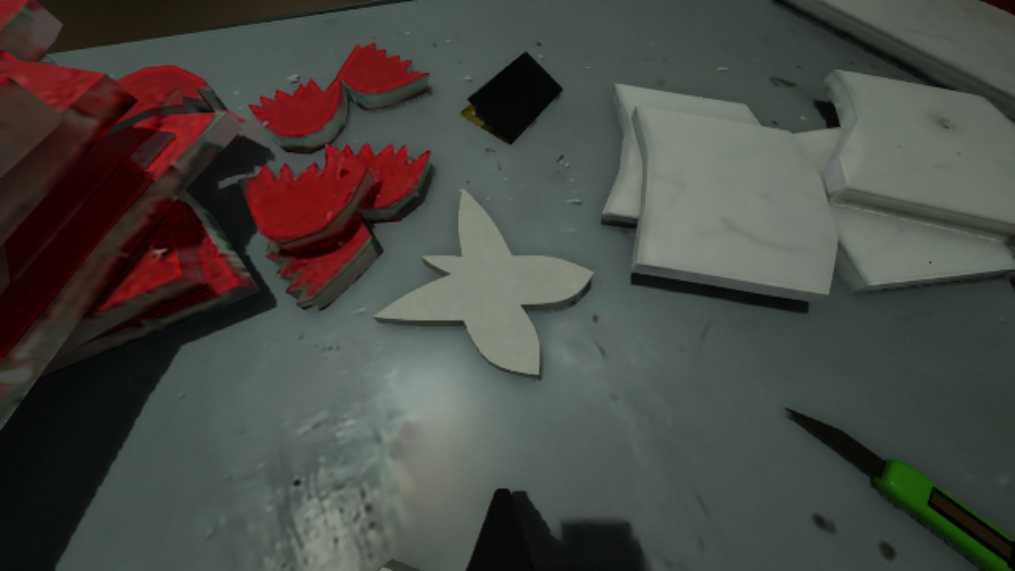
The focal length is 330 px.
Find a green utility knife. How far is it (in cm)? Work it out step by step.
Position in the image: (982, 544)
Endpoints: (891, 501), (915, 467)
Size in pixels = √((915 - 891)² + (501 - 467)²) = 42 px
Real size ≈ 1.6 cm
Distance = focal length · real size / size in pixels = 330 · 1.6 / 42 = 12.6 cm
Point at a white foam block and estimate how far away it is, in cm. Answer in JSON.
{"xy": [963, 145], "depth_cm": 18.8}
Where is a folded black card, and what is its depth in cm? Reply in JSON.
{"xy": [522, 91], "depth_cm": 23.0}
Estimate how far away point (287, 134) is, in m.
0.203
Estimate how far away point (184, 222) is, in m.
0.157
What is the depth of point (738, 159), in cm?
18.4
